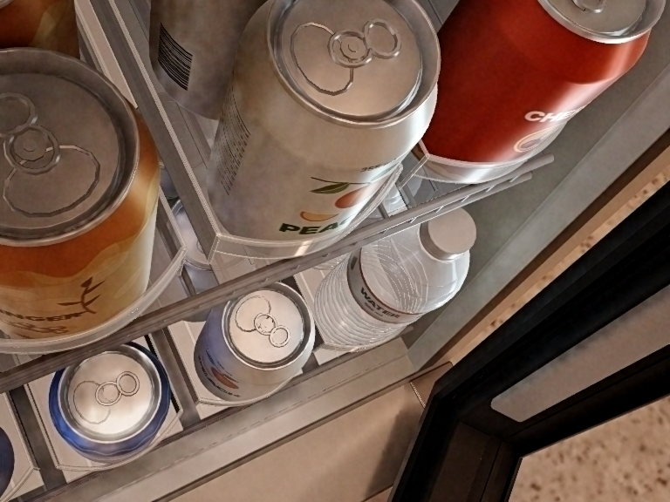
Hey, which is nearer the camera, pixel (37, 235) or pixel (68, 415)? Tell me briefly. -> The closer one is pixel (37, 235).
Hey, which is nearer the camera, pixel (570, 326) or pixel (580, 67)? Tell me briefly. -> The closer one is pixel (580, 67).
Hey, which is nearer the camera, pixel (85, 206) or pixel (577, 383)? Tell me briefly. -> The closer one is pixel (85, 206).
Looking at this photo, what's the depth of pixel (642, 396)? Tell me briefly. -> 42.4 cm or so.
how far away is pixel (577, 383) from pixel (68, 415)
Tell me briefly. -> Looks like 28.4 cm.
